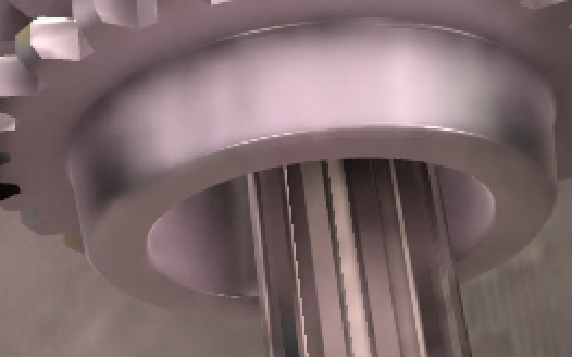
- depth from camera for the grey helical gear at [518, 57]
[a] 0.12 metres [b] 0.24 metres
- [a] 0.12 metres
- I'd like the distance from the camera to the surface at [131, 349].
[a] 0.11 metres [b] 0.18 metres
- [b] 0.18 metres
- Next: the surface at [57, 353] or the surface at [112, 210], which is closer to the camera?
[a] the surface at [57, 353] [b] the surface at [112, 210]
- [b] the surface at [112, 210]
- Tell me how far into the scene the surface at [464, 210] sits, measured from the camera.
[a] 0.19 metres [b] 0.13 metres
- [b] 0.13 metres
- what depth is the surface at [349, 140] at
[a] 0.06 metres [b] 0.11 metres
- [b] 0.11 metres
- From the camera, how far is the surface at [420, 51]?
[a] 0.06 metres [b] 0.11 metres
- [b] 0.11 metres
